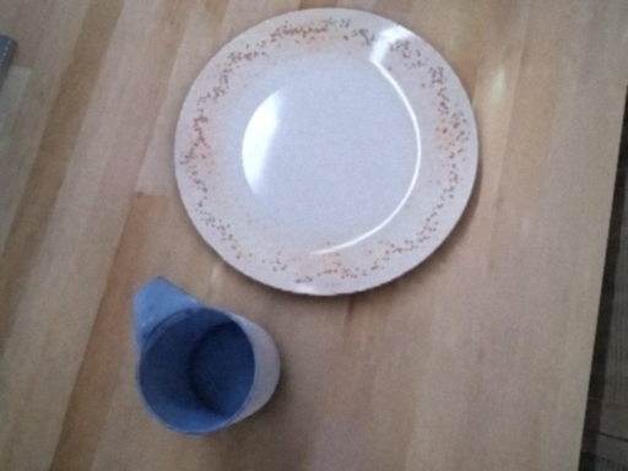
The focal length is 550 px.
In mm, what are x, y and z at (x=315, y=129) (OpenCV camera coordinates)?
(2, -93, 482)

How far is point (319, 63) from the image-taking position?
49.4 centimetres

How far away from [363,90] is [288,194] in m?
0.115

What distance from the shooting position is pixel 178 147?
18.57 inches

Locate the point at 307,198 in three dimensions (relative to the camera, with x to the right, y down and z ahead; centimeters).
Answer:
(-0.6, -3.2, 46.8)

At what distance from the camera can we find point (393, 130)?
0.475 meters

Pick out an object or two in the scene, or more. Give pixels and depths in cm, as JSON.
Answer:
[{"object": "blue cup", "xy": [223, 348], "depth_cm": 44.5}, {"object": "white plate", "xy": [283, 108], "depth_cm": 48.9}]

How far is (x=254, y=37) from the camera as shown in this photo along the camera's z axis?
1.612 ft

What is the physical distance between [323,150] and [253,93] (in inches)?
3.29

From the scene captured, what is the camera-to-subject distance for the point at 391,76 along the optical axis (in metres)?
0.483

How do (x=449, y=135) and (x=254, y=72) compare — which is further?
(x=254, y=72)

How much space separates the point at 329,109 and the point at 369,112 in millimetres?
36

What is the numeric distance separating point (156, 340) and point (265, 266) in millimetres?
117

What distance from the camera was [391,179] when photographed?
0.465 meters

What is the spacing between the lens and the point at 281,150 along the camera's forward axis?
0.480 m

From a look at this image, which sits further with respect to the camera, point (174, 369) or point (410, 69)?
point (410, 69)

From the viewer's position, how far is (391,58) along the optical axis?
0.481m

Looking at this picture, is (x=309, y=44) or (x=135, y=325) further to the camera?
(x=309, y=44)
